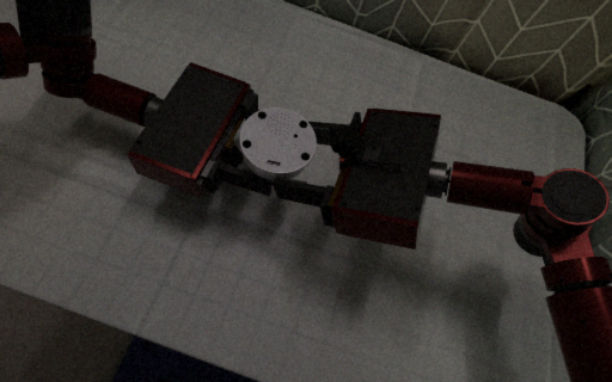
Input: Estimate the distance between the camera and the spot at (74, 294). In m, please. Answer in a sentence.
Output: Looking through the camera, the spot at (74, 294) is about 0.478 m away.
Input: Work out how far the spot at (22, 211) is from the camera's viewpoint. In m, please. Answer in a sentence.
Output: Relative to the camera, the spot at (22, 211) sits at a depth of 0.507 m.
Input: Estimate the distance between the camera and the white battery cover at (259, 154). In m, please. Answer in a sentence.
Output: The white battery cover at (259, 154) appears at a camera distance of 0.442 m.
